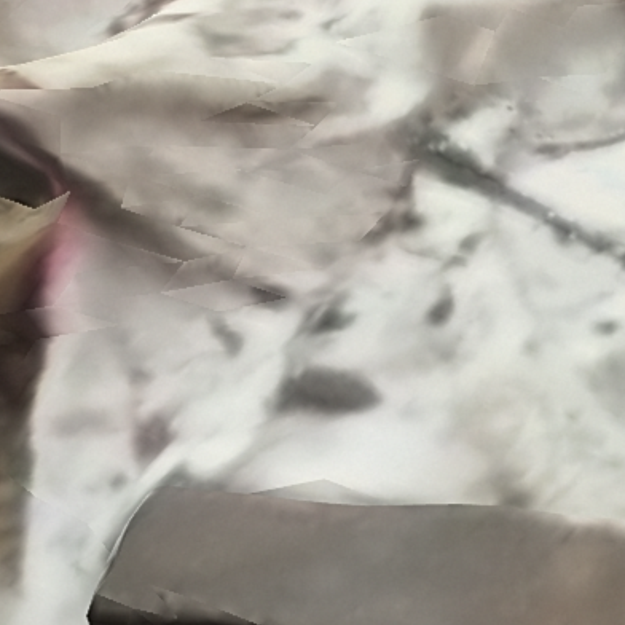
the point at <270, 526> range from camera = 7 in.
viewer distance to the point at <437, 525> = 7 in.
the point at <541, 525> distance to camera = 7 in.
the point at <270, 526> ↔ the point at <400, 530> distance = 1 in.
